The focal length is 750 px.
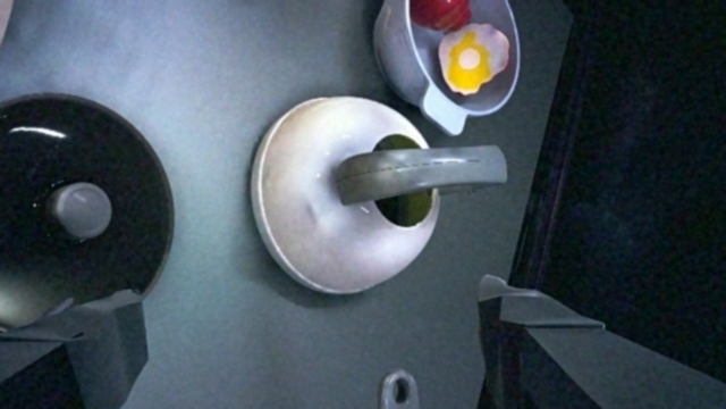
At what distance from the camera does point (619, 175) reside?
60.9 centimetres

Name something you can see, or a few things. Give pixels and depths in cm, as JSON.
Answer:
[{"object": "white kettle", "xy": [357, 188], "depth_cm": 39.7}, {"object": "pan", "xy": [405, 385], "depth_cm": 31.9}]

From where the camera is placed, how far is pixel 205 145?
435 millimetres

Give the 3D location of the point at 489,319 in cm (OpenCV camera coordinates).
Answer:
(2.3, 2.0, 13.3)

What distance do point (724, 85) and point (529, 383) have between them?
54.4 centimetres

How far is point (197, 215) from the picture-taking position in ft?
1.40

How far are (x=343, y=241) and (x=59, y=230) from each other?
15.2 cm

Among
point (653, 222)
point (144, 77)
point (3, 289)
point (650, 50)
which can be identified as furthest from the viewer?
point (650, 50)

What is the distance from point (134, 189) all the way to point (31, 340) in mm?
278

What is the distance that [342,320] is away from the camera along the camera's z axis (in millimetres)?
484

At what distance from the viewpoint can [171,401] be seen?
400 millimetres

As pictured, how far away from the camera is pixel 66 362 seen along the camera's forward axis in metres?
0.12

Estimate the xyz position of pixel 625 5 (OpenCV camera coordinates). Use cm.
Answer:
(25.2, -19.1, 71.6)

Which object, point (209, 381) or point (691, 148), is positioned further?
point (691, 148)

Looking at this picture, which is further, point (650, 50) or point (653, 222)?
point (650, 50)

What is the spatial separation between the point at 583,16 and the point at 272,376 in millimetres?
468

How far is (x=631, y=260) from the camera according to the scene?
558mm

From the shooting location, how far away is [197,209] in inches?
16.78
